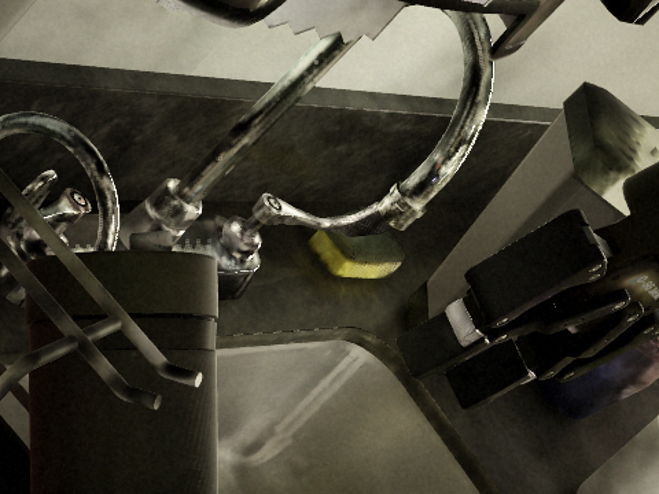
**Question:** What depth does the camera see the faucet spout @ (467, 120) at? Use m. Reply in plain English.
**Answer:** I'd estimate 1.3 m.

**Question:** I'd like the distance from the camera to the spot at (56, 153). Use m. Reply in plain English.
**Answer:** Somewhere near 1.4 m.

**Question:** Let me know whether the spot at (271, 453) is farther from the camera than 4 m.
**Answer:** no

